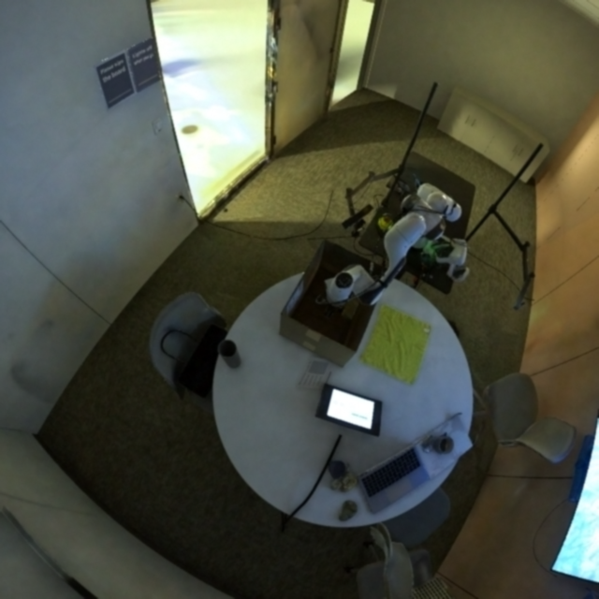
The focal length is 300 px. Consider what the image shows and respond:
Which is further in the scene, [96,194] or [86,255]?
[86,255]

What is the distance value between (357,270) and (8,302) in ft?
6.134

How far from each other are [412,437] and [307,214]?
211.6 centimetres

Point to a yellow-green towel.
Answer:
[401, 354]

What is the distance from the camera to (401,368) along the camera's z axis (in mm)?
1454

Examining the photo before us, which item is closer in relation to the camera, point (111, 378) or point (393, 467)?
point (393, 467)

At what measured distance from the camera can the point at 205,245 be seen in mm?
2532

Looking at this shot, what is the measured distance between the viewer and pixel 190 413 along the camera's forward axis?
6.348 feet

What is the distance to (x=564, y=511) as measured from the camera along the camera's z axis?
0.911 m

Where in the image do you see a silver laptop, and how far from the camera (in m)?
[378, 482], 1.192 m

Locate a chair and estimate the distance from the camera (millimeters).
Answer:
(520, 409), 1592 millimeters

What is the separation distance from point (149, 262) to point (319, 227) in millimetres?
1515

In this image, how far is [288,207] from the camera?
2783 mm

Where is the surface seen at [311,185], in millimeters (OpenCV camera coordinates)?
(119, -1154, 2936)

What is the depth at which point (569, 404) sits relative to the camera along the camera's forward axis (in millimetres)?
1389

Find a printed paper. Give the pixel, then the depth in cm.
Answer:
(319, 373), 141.7 cm

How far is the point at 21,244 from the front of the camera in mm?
1104

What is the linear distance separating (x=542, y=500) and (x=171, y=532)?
2428 mm

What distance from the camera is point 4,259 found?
40.34 inches

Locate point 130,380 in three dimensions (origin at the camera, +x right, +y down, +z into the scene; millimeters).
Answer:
(-1269, 608, 1983)

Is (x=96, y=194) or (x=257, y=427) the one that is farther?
(x=96, y=194)

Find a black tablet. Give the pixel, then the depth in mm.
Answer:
[331,401], 1305 mm
